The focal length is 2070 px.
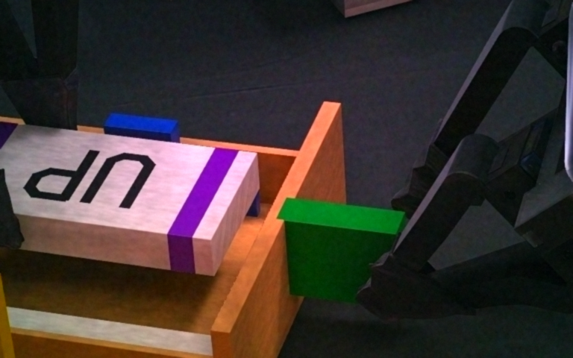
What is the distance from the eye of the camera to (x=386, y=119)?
747 mm

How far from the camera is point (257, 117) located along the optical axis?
75.3 cm

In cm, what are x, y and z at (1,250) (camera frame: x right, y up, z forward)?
(-9.5, -2.4, 68.9)

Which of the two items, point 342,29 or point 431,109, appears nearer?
point 431,109

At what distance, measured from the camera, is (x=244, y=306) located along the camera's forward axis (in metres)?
0.598

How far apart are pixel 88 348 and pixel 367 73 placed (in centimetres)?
20.3

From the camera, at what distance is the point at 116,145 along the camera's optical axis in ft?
2.182

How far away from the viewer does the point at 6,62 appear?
67.2 centimetres

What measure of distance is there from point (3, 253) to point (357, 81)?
15.7 centimetres

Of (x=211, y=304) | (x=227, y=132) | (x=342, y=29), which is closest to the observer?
(x=211, y=304)

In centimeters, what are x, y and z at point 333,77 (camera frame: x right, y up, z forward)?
(1.7, 3.8, 77.2)

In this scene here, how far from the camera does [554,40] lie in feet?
2.000

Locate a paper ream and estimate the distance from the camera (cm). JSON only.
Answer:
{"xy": [122, 202], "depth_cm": 63.9}

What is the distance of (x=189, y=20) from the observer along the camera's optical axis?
813mm

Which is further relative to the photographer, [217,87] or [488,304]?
[217,87]

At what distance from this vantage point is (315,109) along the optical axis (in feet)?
2.478

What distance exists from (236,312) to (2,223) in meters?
0.082
